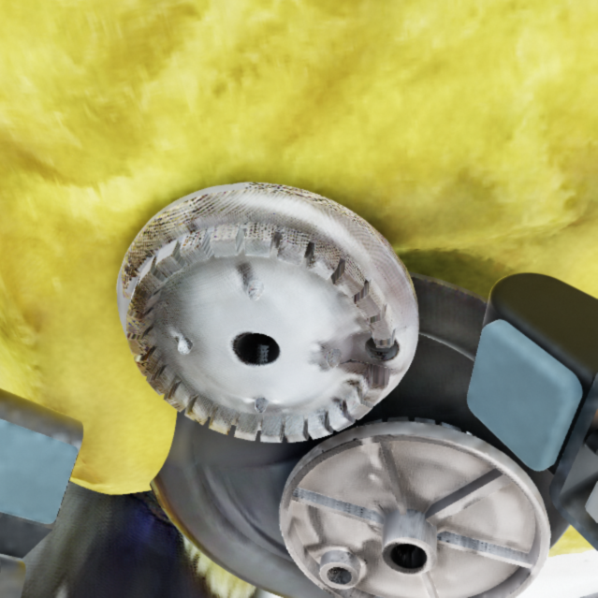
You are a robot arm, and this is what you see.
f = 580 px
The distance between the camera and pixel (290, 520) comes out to 17 centimeters.
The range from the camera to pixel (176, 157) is 12 centimeters.
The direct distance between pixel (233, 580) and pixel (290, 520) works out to 5 centimeters.
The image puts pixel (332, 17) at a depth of 11 centimeters.
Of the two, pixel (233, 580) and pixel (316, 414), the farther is pixel (233, 580).
